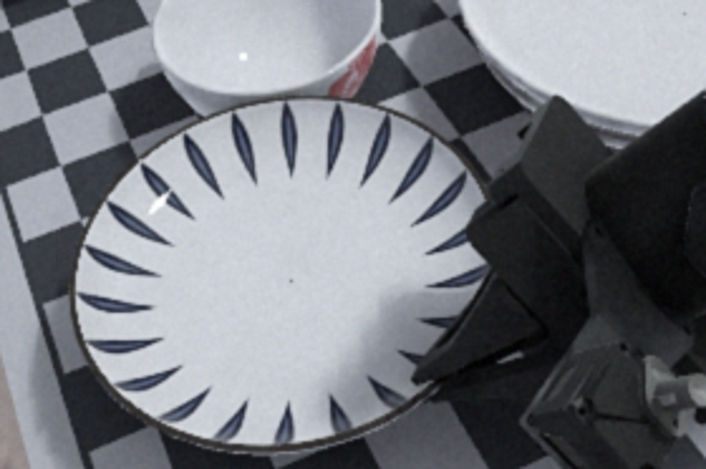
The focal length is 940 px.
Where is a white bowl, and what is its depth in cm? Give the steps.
Position in the image: (230, 1)
Opposite edges: (151, 40), (380, 12)
Size in the image = √((380 - 151)² + (40 - 12)²) = 231 px
Physical size ≈ 11.5 cm
Distance = focal length × physical size / size in the image = 940 × 11.5 / 231 = 46.8 cm
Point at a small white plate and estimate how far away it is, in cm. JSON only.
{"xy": [223, 303], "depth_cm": 40.4}
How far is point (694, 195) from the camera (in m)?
0.26
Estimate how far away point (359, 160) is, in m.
0.43
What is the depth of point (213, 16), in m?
0.51
